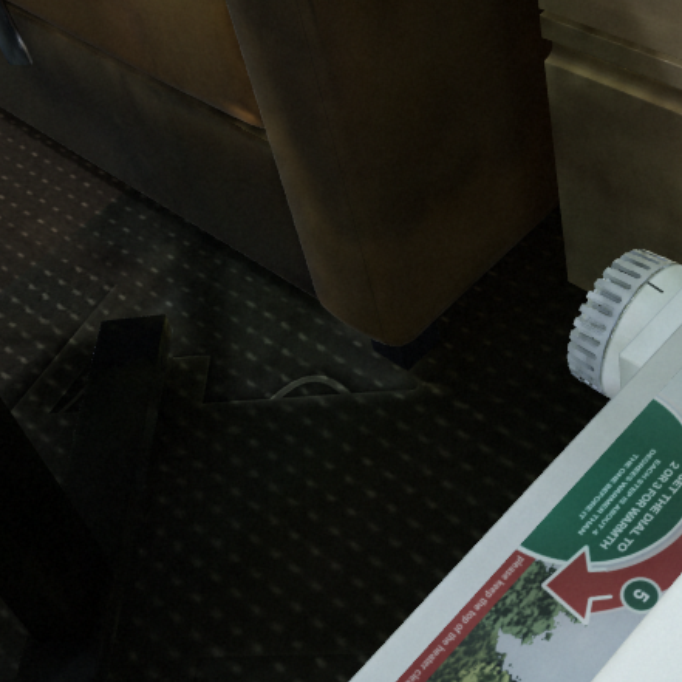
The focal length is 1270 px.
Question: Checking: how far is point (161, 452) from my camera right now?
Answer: 1.24 metres

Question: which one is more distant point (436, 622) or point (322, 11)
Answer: point (322, 11)

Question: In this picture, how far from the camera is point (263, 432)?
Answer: 1.23 metres

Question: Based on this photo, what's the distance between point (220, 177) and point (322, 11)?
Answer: 0.34 metres

